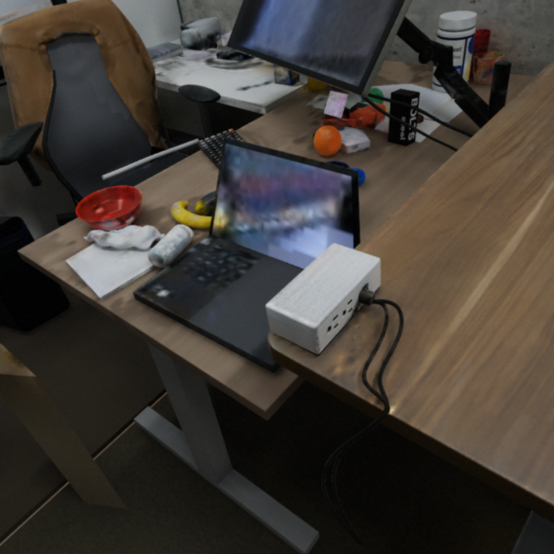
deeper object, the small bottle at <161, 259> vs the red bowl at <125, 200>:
red bowl
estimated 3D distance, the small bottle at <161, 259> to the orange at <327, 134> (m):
0.56
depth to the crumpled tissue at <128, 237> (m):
1.01
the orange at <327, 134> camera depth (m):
1.24
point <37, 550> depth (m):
1.29
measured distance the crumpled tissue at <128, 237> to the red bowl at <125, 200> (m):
0.20
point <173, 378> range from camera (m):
1.06
